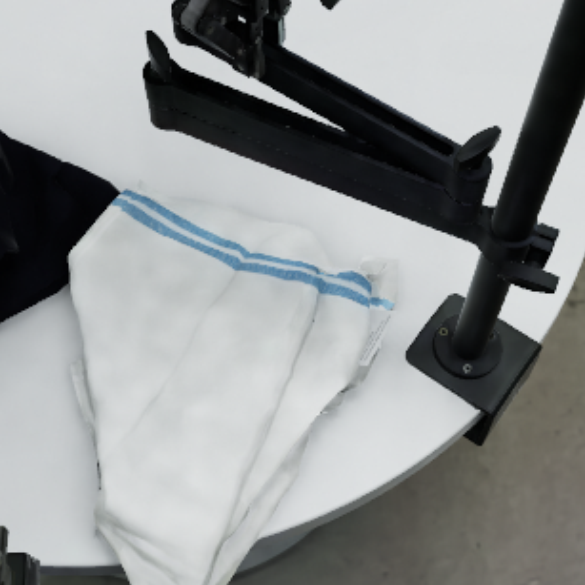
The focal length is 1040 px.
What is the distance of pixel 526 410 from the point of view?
1581 millimetres

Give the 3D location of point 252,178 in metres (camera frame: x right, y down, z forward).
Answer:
(-0.036, -0.102, 0.926)

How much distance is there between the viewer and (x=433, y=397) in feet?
2.715

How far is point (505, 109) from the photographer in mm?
968

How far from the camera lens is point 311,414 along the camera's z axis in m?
0.771

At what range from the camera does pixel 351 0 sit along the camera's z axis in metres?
1.032

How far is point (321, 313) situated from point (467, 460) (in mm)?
810

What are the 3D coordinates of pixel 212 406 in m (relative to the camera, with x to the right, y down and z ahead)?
(-0.058, 0.083, 0.764)

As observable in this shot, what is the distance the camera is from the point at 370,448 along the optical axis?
806 millimetres

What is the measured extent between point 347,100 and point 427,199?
0.083m

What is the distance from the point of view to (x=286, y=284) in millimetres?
810

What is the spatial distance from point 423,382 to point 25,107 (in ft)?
1.465

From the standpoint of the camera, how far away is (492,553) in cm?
147.6

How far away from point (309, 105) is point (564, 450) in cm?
101.5
